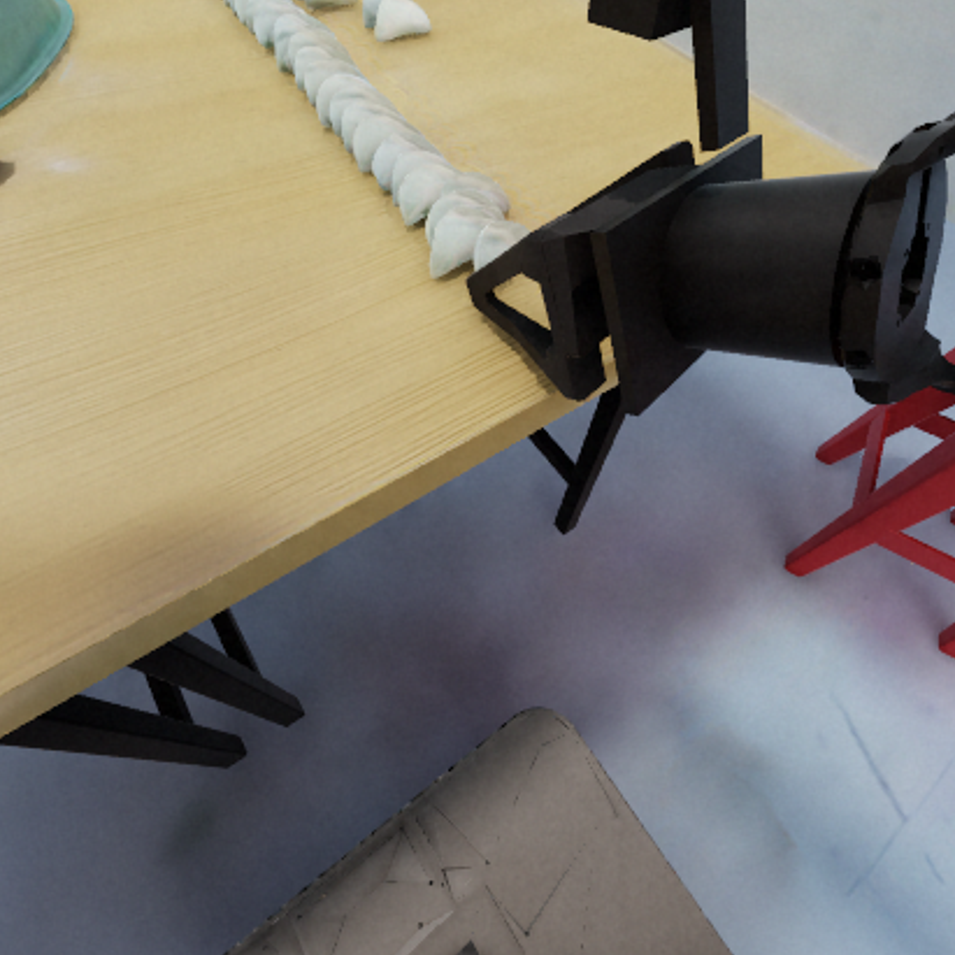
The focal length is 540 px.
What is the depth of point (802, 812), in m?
0.80
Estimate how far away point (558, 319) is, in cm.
19.3
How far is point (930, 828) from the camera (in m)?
0.81
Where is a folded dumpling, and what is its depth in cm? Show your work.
Location: (458, 240)
Edge pixels: (433, 278), (472, 209)
Size in the image = sqrt((472 - 433)^2 + (278 - 209)^2) = 79 px
Actual size ≈ 4.0 cm
Depth = focal length * actual size / size in the image = 540 * 4.0 / 79 = 27.3 cm
